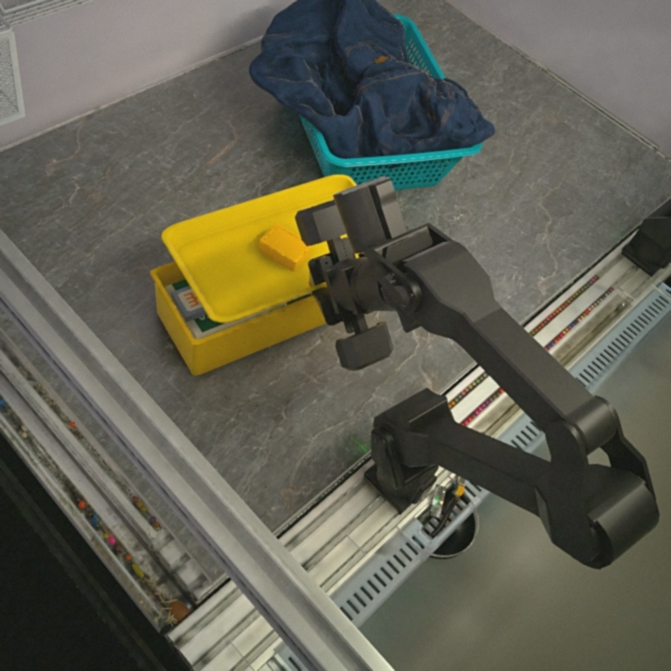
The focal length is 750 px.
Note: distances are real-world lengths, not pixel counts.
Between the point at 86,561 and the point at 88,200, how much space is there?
2.662 feet

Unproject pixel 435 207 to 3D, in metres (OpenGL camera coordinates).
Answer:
(0.160, 0.205, -1.205)

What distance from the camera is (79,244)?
104.8 centimetres

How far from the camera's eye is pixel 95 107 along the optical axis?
47.94 inches

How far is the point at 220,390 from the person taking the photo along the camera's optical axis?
953 mm

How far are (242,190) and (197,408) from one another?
0.384 m

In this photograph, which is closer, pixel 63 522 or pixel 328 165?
pixel 328 165

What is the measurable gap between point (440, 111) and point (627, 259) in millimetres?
392

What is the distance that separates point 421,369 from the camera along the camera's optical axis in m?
1.023

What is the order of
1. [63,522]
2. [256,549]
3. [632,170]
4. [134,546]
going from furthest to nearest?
[63,522] → [632,170] → [134,546] → [256,549]

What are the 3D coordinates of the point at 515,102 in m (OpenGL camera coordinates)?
(0.334, 0.433, -1.401)

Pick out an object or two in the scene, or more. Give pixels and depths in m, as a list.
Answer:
- orange-yellow block (278, 243): 0.938 m
- yellow bin (234, 338): 0.930 m
- turquoise plastic basket (333, 166): 1.106 m

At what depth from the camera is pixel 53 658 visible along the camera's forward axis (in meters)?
1.434

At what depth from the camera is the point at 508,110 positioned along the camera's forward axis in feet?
4.543

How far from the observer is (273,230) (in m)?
0.948

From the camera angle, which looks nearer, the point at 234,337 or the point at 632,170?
the point at 234,337

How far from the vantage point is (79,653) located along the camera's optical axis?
1.446m

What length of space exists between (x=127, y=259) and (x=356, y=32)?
1.666 ft
